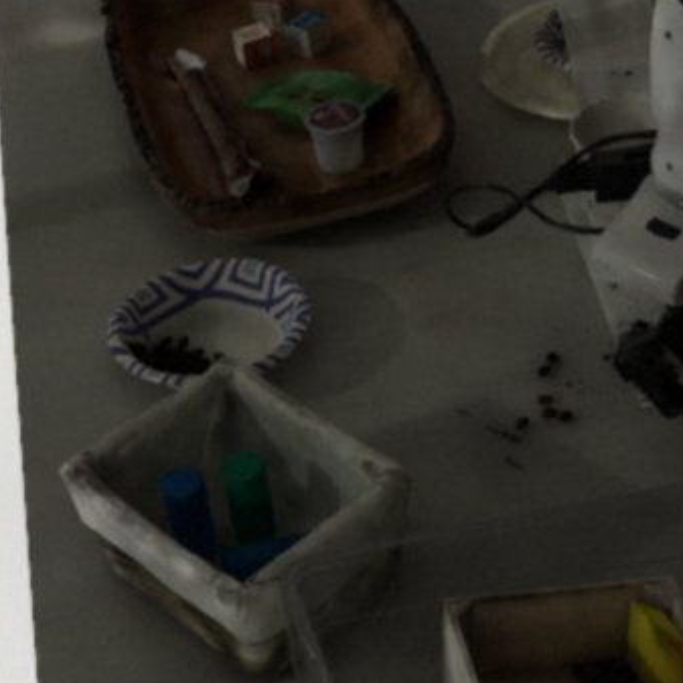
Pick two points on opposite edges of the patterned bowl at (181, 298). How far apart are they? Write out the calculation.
Physical span: about 15.1 cm
Opposite edges: (107, 340), (310, 305)
Apparent span = sqrt((310 - 107)^2 + (340 - 305)^2) = 206 px
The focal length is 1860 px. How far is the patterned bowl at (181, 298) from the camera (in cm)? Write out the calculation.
Distance = focal length * physical span / apparent span = 1860 * 15.1 / 206 = 136.3 cm
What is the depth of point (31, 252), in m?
1.548
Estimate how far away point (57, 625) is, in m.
1.198
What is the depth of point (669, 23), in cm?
101.3
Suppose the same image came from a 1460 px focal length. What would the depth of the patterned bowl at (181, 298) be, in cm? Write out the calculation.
Distance = focal length * physical span / apparent span = 1460 * 15.1 / 206 = 107.0 cm
